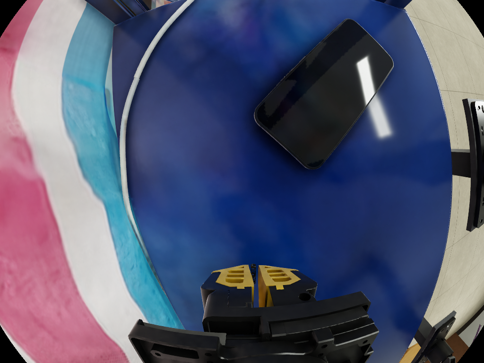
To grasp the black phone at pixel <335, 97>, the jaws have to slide right.
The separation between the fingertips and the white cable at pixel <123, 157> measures 0.17 meters.
